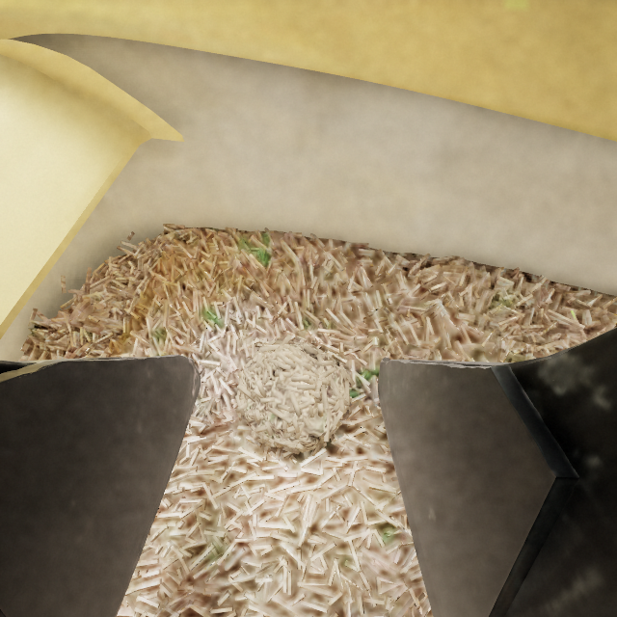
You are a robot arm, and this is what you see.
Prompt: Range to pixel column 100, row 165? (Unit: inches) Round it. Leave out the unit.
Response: 3

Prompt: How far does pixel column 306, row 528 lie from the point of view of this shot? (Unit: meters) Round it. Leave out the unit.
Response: 0.11

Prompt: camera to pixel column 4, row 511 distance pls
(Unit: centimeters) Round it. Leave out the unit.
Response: 4

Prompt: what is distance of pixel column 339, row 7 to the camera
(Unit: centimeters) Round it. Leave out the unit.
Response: 6

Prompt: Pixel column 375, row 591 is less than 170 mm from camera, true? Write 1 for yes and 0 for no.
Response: 1

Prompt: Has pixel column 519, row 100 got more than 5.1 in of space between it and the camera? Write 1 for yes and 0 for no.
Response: 0

